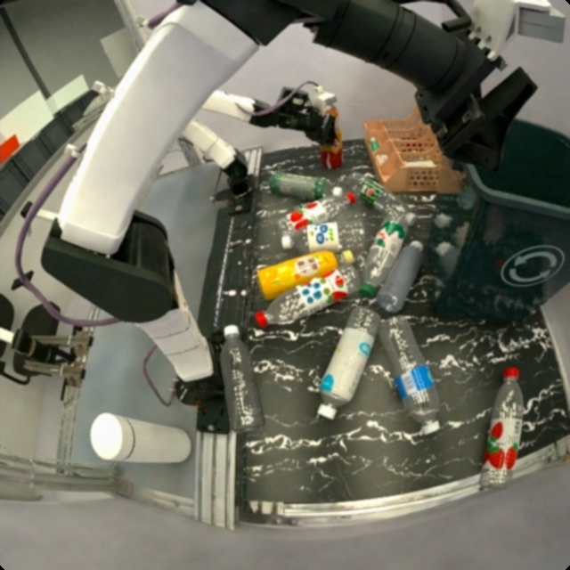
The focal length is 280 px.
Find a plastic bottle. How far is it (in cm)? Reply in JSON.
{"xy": [285, 307], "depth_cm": 54.6}
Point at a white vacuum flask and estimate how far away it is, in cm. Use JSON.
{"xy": [169, 443], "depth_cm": 41.1}
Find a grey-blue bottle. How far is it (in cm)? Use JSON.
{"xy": [388, 291], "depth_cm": 51.9}
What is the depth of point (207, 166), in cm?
103.6
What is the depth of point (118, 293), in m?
0.198
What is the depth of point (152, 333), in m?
0.285
